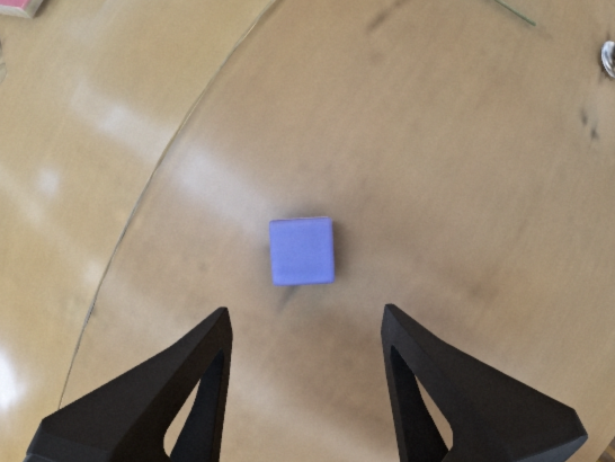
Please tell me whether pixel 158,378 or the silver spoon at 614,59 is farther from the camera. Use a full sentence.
Of pixel 158,378 and the silver spoon at 614,59, the one farther from the camera is the silver spoon at 614,59.
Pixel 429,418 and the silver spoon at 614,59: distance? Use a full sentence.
The actual distance between pixel 429,418 and the silver spoon at 614,59 is close to 11.8 in.
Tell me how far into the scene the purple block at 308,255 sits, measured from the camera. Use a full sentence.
The estimated depth of the purple block at 308,255 from the camera is 5.9 in.
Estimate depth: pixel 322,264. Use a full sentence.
Pixel 322,264 sits 5.9 in from the camera.
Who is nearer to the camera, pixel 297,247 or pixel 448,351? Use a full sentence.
From the camera's viewpoint, the closer of pixel 297,247 and pixel 448,351 is pixel 448,351.
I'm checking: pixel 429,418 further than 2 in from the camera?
Yep
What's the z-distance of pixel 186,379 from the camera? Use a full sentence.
The z-distance from the camera to pixel 186,379 is 2.8 in.
